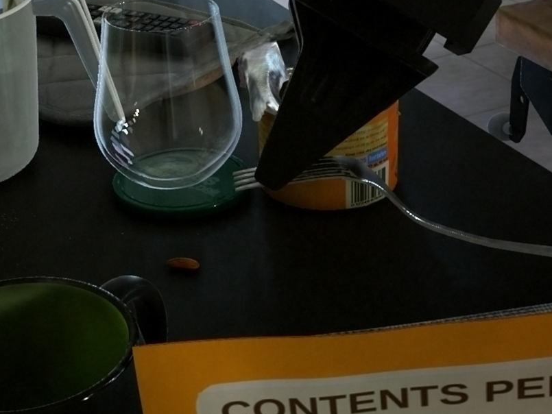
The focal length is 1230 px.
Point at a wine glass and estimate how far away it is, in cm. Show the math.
Pixel: (182, 115)
Edge pixels: (96, 91), (237, 91)
Size in the image = 237 - 96 = 141 px
Real size ~ 8.4 cm
Distance from the camera = focal length * real size / size in the image = 1230 * 8.4 / 141 = 73.3 cm
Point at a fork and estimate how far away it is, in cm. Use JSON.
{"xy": [332, 168], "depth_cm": 47.5}
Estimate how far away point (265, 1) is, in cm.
108.2
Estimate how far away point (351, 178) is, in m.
0.469
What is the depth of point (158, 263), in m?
0.694
